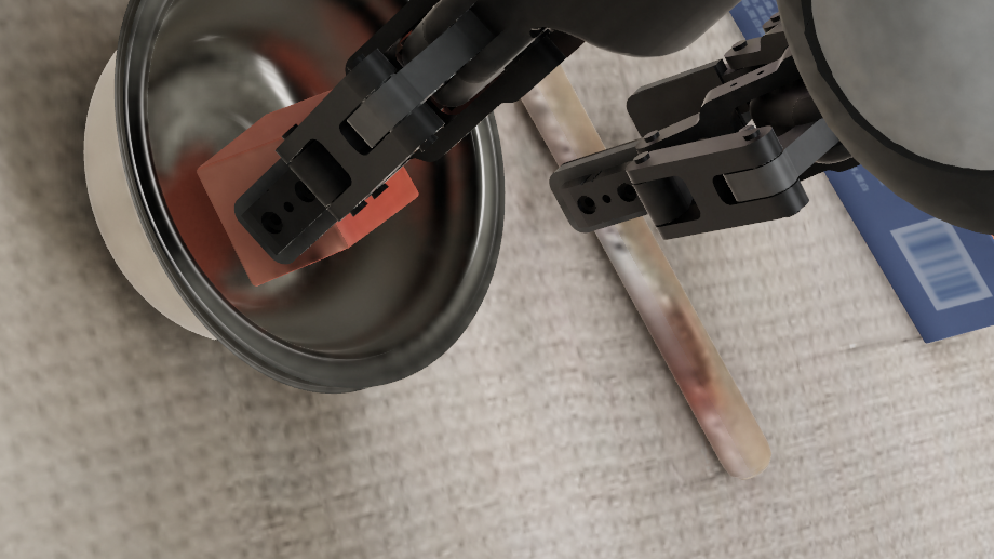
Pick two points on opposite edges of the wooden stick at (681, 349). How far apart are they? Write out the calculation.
Real size ~ 1.6 cm
Opposite edges: (664, 359), (708, 335)
Apparent size = sqrt((708 - 664)**2 + (359 - 335)**2) = 50 px
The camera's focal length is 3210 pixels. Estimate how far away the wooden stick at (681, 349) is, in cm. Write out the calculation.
Depth = focal length * real size / apparent size = 3210 * 1.6 / 50 = 102.7 cm
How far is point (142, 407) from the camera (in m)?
0.860
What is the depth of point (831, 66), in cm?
60.4
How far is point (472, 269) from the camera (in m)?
0.886
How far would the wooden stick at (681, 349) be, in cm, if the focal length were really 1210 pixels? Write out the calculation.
Depth = focal length * real size / apparent size = 1210 * 1.6 / 50 = 38.7 cm
